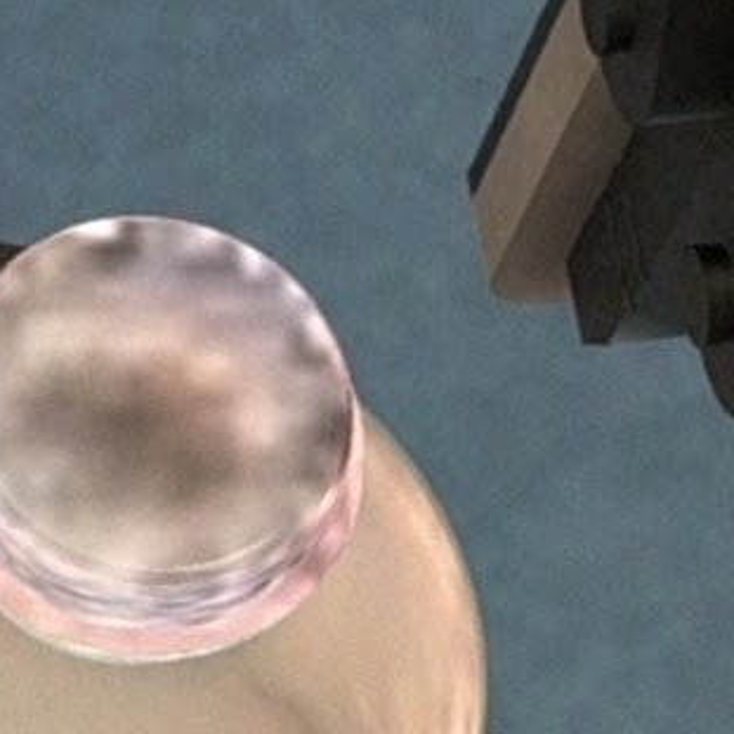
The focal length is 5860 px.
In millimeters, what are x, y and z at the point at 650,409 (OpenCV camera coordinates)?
(31, 5, 646)

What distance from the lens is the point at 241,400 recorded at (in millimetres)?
391

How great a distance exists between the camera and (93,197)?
0.645m

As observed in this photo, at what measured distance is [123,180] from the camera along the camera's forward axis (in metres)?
0.646

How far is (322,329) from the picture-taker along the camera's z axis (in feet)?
1.292

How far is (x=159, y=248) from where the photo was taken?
39.4 centimetres

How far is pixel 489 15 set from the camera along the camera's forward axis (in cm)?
66.1

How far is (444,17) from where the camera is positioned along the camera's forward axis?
2.166 feet

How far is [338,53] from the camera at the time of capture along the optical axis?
0.656 m

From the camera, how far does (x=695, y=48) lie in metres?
0.284

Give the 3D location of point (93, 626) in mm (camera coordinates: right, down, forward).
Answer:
(-18, 17, 393)
